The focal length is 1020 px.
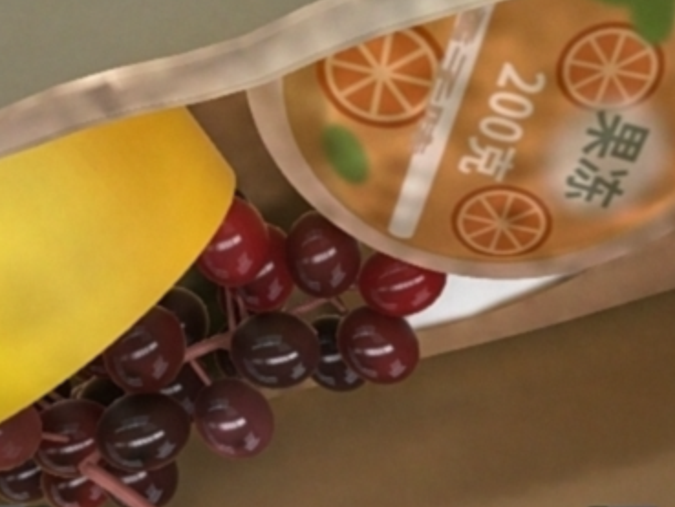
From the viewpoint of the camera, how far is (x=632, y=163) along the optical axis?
0.617 ft

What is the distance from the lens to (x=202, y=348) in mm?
250

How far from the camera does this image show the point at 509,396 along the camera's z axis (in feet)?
0.835

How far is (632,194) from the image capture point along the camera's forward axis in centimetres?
19.3

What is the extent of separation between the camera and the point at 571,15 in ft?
0.558

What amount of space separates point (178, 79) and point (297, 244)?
0.488ft

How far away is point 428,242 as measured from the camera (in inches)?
8.48

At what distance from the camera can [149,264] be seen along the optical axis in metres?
0.187

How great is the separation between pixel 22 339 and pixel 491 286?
12.0 centimetres

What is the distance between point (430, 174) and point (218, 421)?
0.085 m

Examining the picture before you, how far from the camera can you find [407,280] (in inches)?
9.37

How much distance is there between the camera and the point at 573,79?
178 mm

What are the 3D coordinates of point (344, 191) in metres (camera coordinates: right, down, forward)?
(0.002, -0.013, 0.211)

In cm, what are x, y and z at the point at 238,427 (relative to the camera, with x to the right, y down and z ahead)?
(-2.3, 4.2, 24.6)

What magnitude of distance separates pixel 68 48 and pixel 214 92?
23 millimetres

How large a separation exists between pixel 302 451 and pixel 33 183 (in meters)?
0.116

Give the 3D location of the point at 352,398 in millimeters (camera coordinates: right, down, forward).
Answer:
(4, 39, 277)
